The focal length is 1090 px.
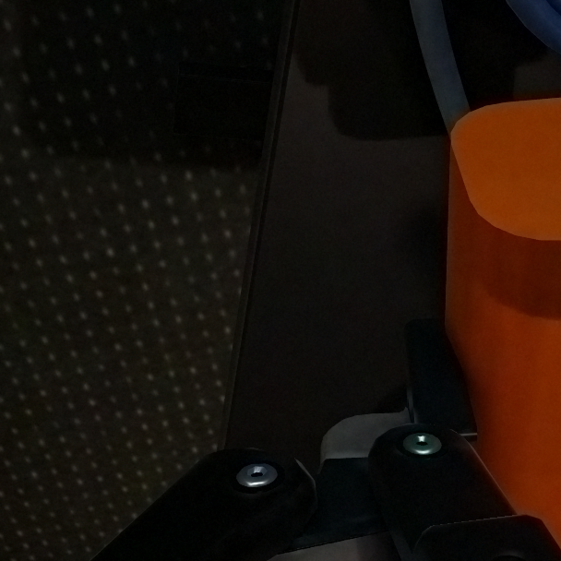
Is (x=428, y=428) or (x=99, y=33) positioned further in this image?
(x=99, y=33)

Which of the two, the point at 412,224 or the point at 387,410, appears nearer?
the point at 412,224

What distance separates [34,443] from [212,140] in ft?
1.596

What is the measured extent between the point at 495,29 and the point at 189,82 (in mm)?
814

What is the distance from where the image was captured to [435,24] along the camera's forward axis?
0.193m

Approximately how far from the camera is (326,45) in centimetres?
20.4

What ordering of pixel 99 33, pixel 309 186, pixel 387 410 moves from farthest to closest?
pixel 99 33 > pixel 387 410 > pixel 309 186

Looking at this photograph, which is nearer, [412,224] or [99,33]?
[412,224]

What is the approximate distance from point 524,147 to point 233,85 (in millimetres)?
885

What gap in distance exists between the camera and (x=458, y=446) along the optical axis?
0.395ft

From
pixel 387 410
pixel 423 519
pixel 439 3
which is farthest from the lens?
pixel 387 410

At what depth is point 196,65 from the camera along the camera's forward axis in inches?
39.63

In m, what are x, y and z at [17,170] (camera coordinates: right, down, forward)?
(-0.261, -0.110, 1.091)

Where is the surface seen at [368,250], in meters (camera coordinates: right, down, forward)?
(0.019, -0.007, 0.237)

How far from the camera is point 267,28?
3.297 ft

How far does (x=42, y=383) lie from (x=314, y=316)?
107.8 cm

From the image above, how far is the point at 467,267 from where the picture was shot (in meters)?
0.133

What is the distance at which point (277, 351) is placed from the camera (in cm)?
25.5

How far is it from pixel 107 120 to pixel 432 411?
0.959 metres

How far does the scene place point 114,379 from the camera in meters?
1.286

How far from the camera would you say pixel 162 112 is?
105.7cm

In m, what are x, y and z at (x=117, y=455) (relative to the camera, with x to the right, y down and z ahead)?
(-0.201, 0.216, 1.371)

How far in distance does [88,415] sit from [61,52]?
1.596ft
